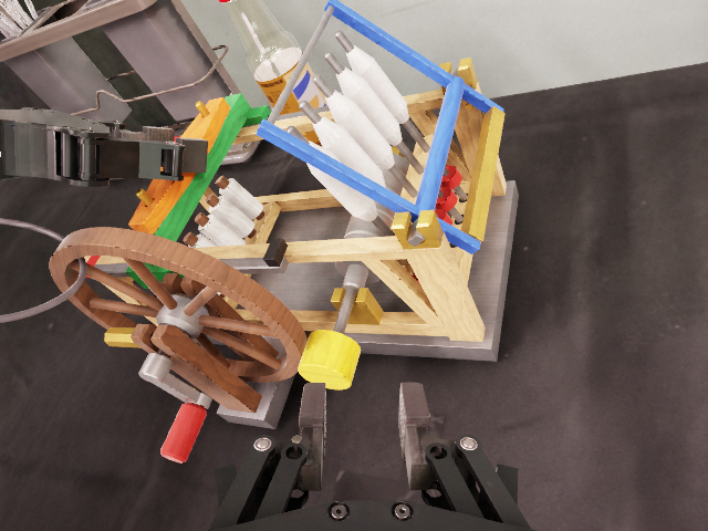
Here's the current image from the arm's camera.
Do I correct left or right to get aligned with the wheel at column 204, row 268? -> left
How far past the fingertips, in the pointing direction, is the crank? Measure in cm. -> roughly 6.7 cm
quick check: the green wooden beam at column 241, row 115 left or right of the tool tip -> left
Q: lateral offset of the yellow cylinder at column 321, row 356 from the end effector's fingertips. Measure in cm. -> left by 1.8 cm
Nearer to the end effector: the surface at column 229, row 356 or the surface at column 100, row 401? -> the surface at column 229, row 356
